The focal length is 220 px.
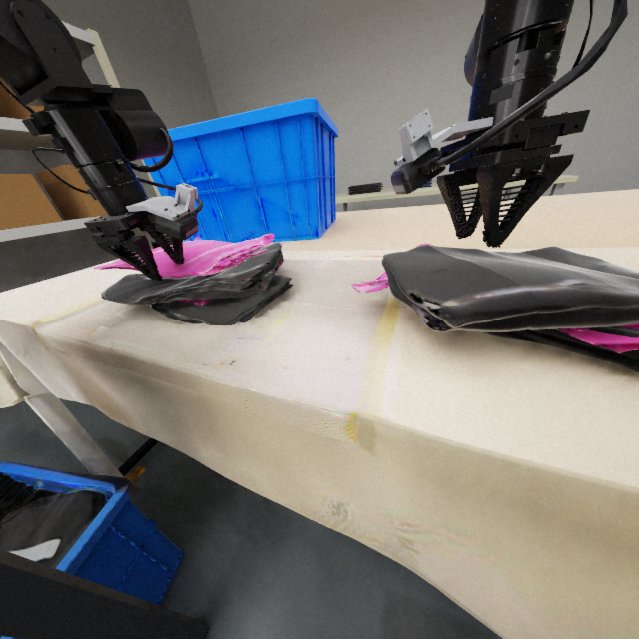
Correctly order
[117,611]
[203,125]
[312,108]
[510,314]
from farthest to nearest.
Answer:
[203,125]
[312,108]
[117,611]
[510,314]

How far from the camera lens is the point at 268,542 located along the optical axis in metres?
0.66

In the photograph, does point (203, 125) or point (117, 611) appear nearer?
point (117, 611)

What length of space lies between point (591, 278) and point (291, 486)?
0.34m

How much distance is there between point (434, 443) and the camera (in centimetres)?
14.9

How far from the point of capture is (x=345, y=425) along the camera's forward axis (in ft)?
0.57

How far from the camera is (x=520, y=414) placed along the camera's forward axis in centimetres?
14.9

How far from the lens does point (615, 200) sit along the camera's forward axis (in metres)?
0.69

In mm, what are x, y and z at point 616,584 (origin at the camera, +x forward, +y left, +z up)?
(143, -193, -172)

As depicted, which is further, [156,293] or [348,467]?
[156,293]

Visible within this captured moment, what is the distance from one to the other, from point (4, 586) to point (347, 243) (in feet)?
2.41

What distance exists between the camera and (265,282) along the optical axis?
1.040ft

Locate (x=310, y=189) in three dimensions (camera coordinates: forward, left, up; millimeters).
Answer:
(610, 26, 361)

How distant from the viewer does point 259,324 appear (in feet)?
0.93

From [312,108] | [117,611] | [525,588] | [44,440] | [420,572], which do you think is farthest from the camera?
[44,440]

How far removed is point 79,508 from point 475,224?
0.89m

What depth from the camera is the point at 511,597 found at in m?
0.20

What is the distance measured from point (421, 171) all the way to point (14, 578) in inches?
23.64

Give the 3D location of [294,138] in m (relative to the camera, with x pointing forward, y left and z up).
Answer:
(0.552, 0.064, 0.454)

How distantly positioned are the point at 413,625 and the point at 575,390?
745 millimetres

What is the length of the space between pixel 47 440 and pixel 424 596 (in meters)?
1.63

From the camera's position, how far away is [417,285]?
0.18 metres
